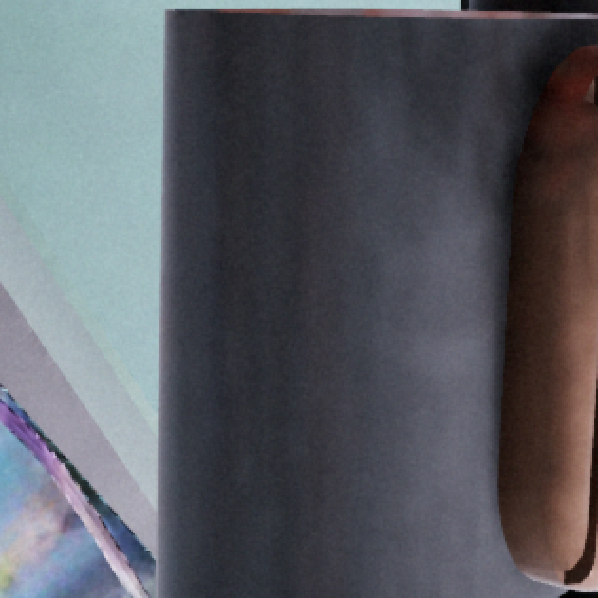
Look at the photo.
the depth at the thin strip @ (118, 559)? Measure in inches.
10.0
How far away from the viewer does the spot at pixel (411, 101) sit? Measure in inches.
1.8
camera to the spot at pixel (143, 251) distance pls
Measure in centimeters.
15.4
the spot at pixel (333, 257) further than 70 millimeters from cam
no
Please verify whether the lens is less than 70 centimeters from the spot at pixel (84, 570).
yes
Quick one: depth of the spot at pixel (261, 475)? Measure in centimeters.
4.7
